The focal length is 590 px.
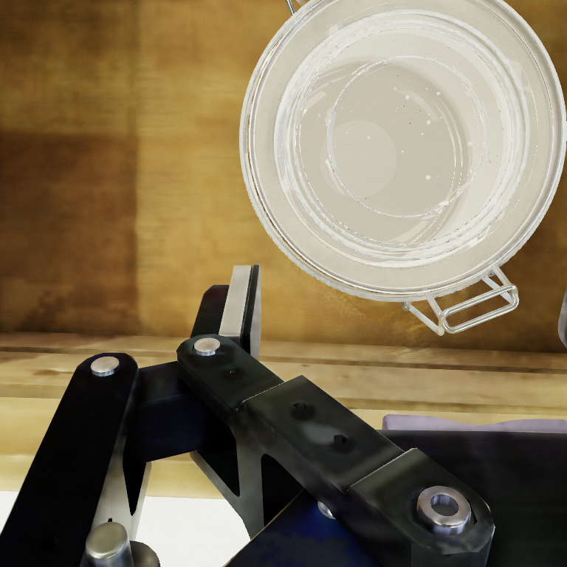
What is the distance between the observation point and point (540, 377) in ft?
0.749

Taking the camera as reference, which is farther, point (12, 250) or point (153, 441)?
point (12, 250)

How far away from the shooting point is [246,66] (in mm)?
257

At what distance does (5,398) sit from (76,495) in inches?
4.67

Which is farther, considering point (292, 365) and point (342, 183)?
point (292, 365)

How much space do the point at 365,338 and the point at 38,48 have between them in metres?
0.194

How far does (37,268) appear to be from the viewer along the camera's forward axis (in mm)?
269

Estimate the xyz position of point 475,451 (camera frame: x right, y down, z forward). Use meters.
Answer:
(0.030, 0.026, 0.091)

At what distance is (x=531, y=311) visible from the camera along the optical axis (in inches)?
10.50

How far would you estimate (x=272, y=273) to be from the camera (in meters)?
0.267

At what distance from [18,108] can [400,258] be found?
19.2cm

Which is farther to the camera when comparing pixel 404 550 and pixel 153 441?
pixel 153 441

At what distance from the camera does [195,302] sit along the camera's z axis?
0.885 feet

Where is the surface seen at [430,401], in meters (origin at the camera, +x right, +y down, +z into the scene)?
(0.048, 0.039, 0.193)

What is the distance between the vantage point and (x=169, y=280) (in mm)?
269

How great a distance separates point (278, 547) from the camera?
76 mm

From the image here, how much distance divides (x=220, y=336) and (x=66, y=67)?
7.66 inches
